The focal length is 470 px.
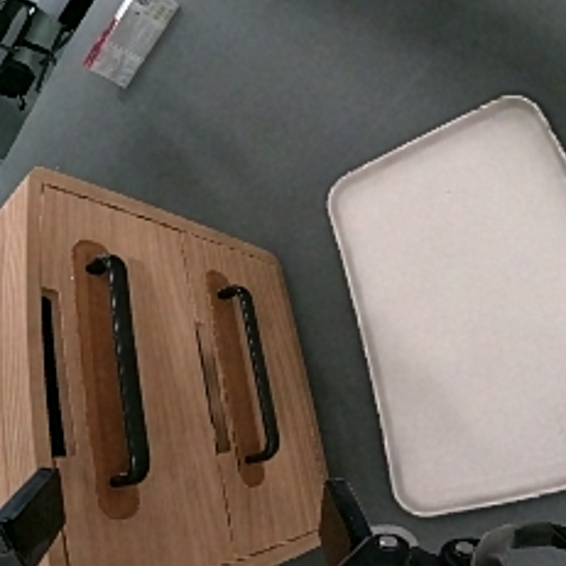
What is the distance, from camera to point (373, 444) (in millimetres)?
472

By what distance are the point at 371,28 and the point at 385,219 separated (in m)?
0.280

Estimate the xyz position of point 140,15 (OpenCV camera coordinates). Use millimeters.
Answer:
(-265, -543, 821)

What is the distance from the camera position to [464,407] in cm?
42.4

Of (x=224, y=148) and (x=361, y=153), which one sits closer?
(x=361, y=153)

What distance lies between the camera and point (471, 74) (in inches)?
19.03

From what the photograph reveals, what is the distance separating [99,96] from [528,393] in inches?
40.32

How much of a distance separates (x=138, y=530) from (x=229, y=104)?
2.039 ft

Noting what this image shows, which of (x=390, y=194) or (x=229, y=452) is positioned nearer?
(x=229, y=452)

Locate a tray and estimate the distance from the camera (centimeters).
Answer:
[471,224], 45.7 centimeters

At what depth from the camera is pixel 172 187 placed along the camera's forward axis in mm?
748

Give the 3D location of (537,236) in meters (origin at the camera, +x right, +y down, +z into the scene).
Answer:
(0.247, -0.049, 0.414)

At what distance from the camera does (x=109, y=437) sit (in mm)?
291

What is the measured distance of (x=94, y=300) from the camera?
0.330 meters

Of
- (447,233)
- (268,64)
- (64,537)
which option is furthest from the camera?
(268,64)

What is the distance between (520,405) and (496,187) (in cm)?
21.3

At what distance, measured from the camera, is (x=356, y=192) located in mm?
543

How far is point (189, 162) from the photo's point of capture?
73.5 cm
